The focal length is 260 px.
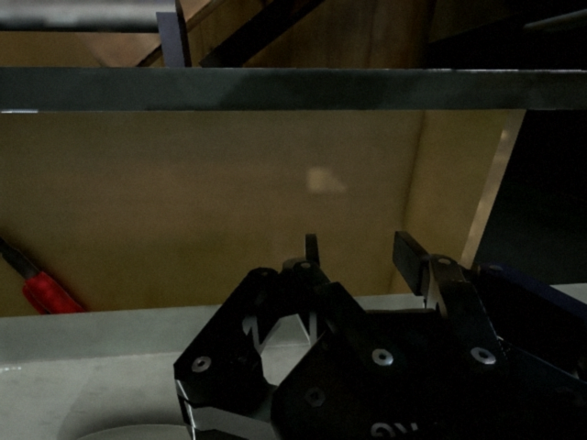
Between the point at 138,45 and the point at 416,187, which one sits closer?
the point at 138,45

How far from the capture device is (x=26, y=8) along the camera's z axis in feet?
0.43

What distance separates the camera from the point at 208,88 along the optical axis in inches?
5.01

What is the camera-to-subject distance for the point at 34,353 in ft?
0.48

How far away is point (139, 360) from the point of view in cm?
14.6

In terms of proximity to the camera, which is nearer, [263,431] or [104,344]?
[263,431]

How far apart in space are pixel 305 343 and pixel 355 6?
1021mm

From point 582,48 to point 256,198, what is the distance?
21.37 inches

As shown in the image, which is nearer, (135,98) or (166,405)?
(135,98)

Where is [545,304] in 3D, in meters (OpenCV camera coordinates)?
(0.088, 0.030, 0.092)

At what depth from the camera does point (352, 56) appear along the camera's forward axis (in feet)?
2.91

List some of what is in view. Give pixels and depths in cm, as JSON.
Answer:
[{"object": "long lighter", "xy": [45, 295], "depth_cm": 29.6}]

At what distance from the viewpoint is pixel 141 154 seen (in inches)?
10.25

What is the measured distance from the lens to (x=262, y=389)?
0.243 ft

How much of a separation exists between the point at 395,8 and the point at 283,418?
3.639 feet

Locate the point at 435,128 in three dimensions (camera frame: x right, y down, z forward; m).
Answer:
(0.135, -0.087, 0.251)

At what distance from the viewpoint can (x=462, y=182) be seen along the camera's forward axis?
21.8cm

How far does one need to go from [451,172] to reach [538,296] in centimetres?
16.2
